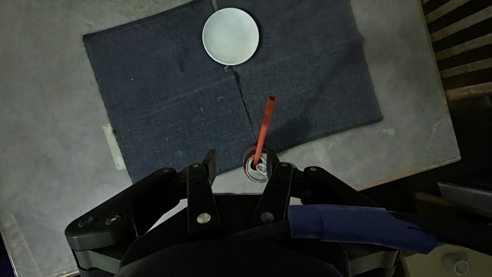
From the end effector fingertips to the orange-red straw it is 79 millimetres.
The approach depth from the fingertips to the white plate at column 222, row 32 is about 326 millimetres.
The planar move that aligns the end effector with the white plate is 56 millimetres left and 199 millimetres up.
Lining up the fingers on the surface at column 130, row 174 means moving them 289 millimetres left and 144 millimetres down.
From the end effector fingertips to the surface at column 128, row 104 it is 405 millimetres.
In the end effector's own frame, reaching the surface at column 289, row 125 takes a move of 114 millimetres right, 26 millimetres down and 273 millimetres forward.
